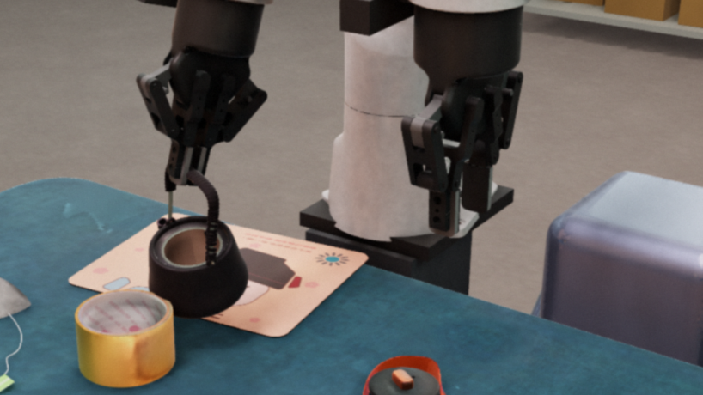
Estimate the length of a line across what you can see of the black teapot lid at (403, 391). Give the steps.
Real span ≈ 6.0 cm
Opposite edges: (369, 391), (439, 391)
Apparent span = 439 - 369 = 70 px
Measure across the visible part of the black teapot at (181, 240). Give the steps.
Real span ≈ 8.1 cm
Opposite edges: (150, 240), (236, 242)
Apparent span = √((236 - 150)² + (242 - 240)²) = 86 px
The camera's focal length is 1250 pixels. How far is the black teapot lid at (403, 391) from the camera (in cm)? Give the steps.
Distance = focal length · real span / apparent span = 1250 · 6.0 / 70 = 107.1 cm
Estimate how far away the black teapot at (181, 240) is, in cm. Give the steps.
Distance = focal length · real span / apparent span = 1250 · 8.1 / 86 = 117.7 cm
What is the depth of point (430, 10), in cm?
84.6
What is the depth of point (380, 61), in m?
1.308
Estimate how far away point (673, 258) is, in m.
1.305
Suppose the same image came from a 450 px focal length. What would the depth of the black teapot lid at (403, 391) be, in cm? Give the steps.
Distance = focal length · real span / apparent span = 450 · 6.0 / 70 = 38.6 cm
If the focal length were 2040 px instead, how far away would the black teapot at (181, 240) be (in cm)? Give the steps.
Distance = focal length · real span / apparent span = 2040 · 8.1 / 86 = 192.1 cm
